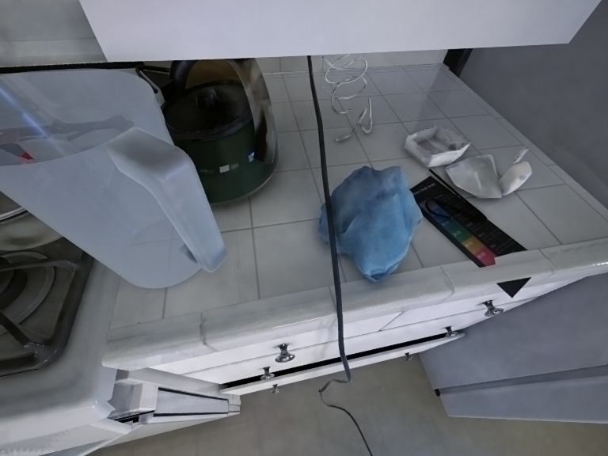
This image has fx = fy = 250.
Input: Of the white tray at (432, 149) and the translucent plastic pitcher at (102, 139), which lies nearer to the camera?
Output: The translucent plastic pitcher
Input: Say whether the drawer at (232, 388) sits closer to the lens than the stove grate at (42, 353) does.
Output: No
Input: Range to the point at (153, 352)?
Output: Approximately 10.6 inches
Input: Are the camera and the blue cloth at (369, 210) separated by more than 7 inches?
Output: Yes
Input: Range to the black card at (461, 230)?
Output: Approximately 14.9 inches
